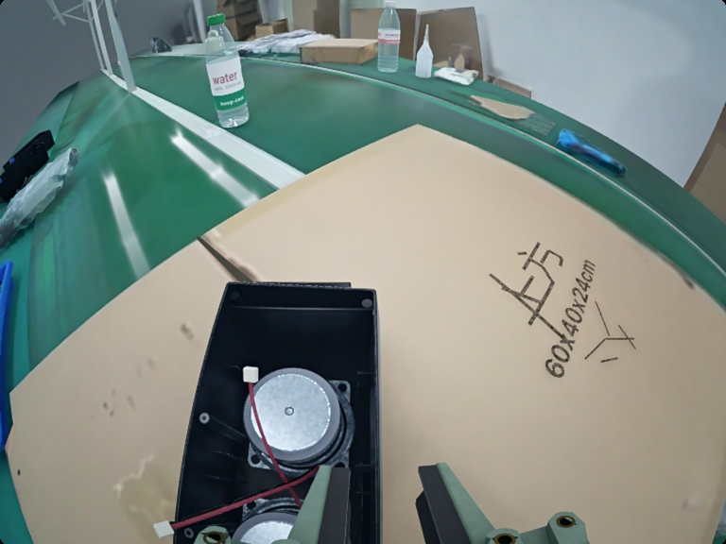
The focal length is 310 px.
measured depth of the small carton at (349, 50) (mm) = 817
the water bottle at (389, 38) → the small carton at (349, 50) length (mm) = 185
farther target (the water bottle at (389, 38), point (106, 412)) = water bottle at (389, 38)
the plastic bag at (34, 193) range from camera (mm) = 345
